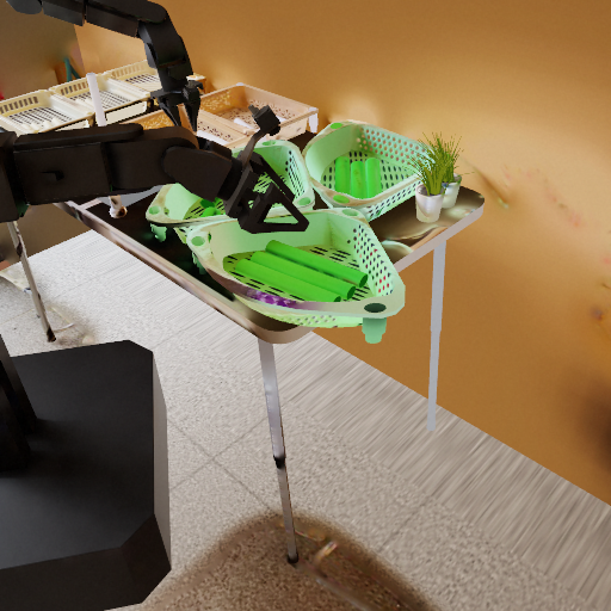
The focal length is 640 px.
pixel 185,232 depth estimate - 1.15 meters
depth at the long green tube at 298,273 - 1.04 meters
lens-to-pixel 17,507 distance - 1.26 meters
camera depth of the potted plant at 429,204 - 1.17 meters
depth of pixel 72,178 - 0.77 meters
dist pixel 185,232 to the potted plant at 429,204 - 0.45 meters
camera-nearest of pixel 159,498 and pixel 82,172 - pixel 82,172
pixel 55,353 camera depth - 1.62 meters
